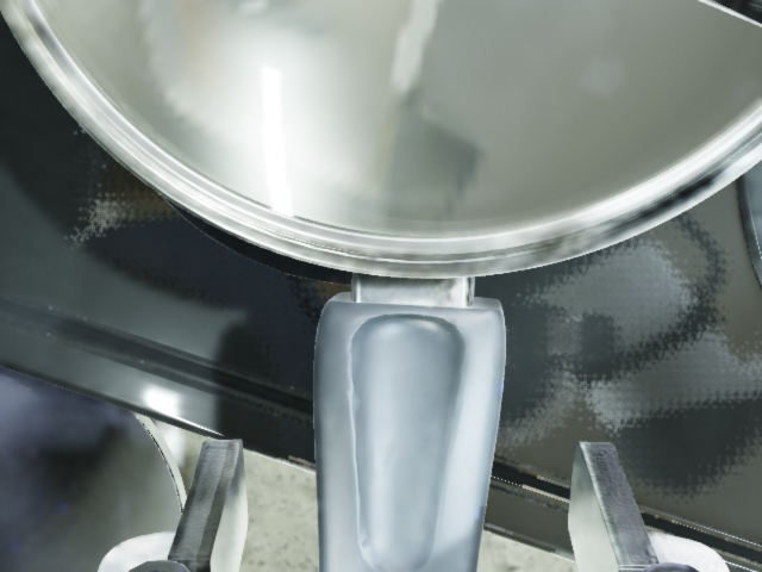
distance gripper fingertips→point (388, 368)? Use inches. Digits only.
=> 0.8
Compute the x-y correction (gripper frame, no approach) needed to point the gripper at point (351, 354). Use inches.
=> 0.4 left, 0.6 up
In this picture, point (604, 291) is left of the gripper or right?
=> right
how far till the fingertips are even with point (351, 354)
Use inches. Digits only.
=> 0.6
